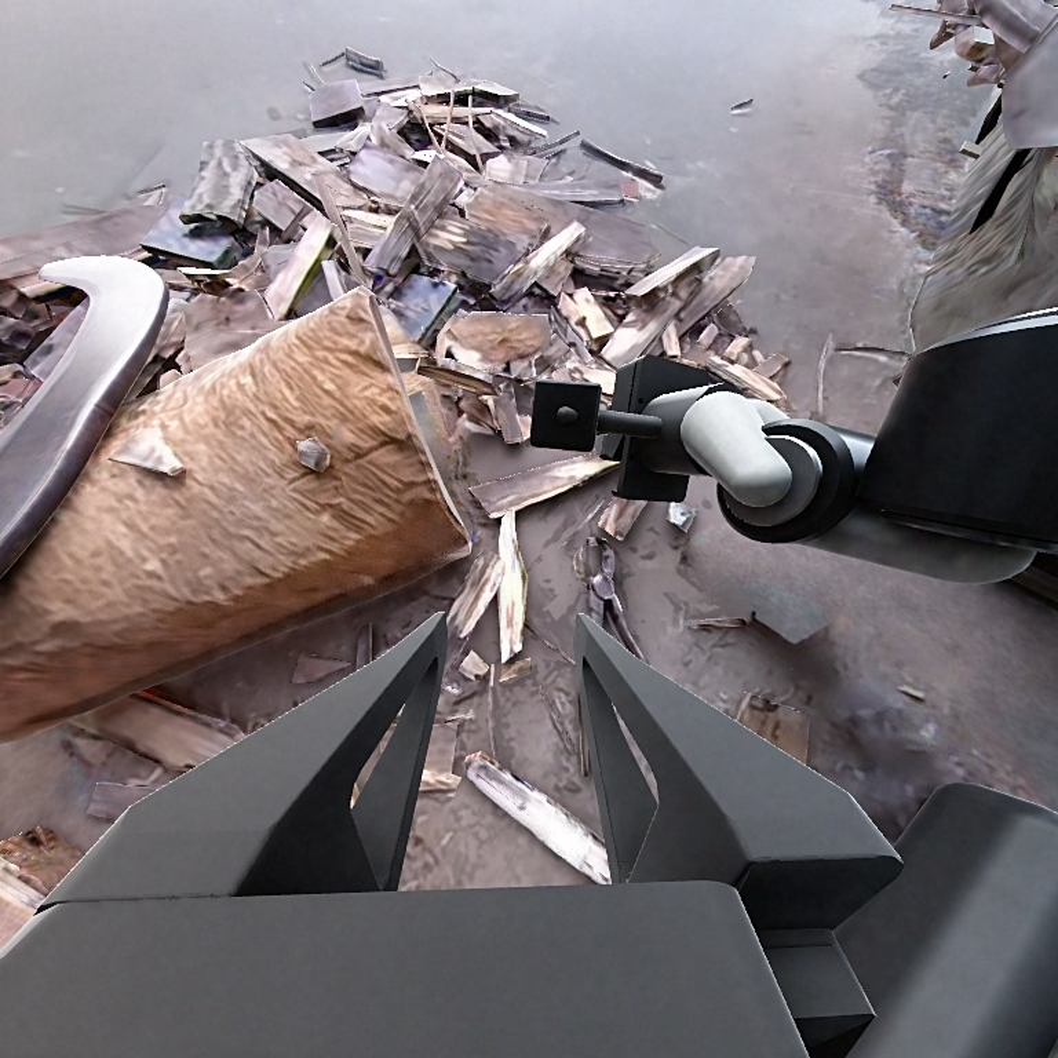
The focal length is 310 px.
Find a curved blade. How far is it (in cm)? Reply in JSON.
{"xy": [105, 347], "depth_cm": 19.3}
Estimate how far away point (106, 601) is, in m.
0.160
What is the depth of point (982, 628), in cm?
29.8
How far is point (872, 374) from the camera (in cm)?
38.6
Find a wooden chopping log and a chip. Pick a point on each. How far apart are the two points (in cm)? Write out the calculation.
Wooden chopping log: pixel (201, 579), depth ~ 17.0 cm
Chip: pixel (148, 451), depth ~ 17.3 cm
Difference in the image plane ~ 7.7 cm
Depth difference = 17.3 - 17.0 = 0.3 cm
Total distance = sqrt(difference in the image plane**2 + depth difference**2) = sqrt(7.7**2 + 0.3**2) = 7.7 cm
